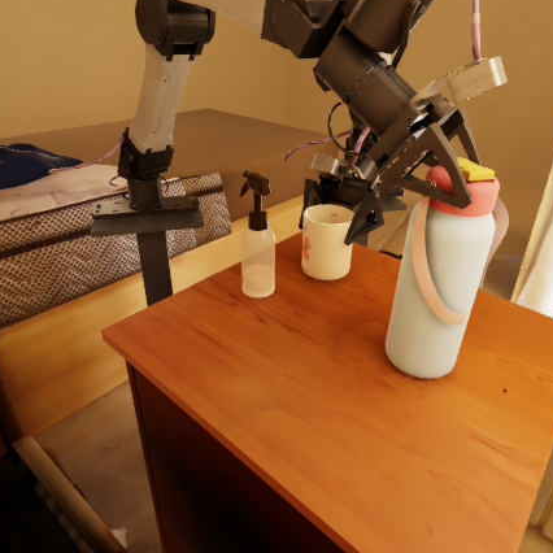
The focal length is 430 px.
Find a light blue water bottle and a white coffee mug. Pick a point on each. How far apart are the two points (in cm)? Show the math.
Light blue water bottle: pixel (443, 291), depth ≈ 43.7 cm
White coffee mug: pixel (323, 231), depth ≈ 64.1 cm
Gap in the image plane ≈ 12.9 cm
Depth gap = 64.1 - 43.7 = 20.4 cm
Total distance = √(gap in the image plane² + depth gap²) = √(12.9² + 20.4²) = 24.1 cm
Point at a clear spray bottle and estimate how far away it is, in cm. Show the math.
Position in the image: (253, 251)
Edge pixels: (241, 262), (275, 262)
Size in pixels = 275 - 241 = 34 px
True size ≈ 4.8 cm
Distance from the camera = focal length × true size / size in pixels = 430 × 4.8 / 34 = 60.7 cm
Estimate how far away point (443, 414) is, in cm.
45.3
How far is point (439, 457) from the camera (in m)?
0.41
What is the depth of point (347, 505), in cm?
36.3
